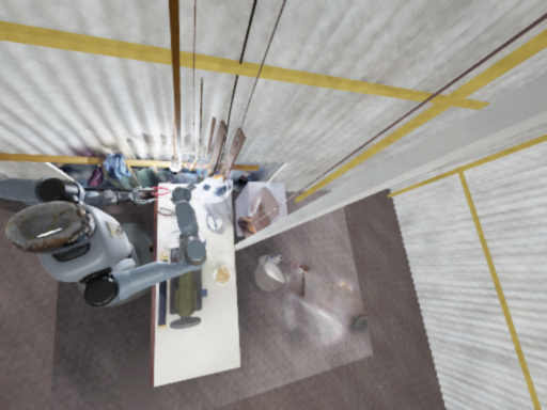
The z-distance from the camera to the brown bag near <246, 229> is 161 cm.
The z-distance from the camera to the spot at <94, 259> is 83 cm.
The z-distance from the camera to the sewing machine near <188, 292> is 120 cm.
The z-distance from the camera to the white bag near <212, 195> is 144 cm.
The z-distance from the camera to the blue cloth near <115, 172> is 133 cm.
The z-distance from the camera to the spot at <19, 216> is 59 cm.
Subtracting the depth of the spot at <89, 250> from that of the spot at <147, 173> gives 69 cm.
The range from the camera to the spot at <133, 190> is 130 cm.
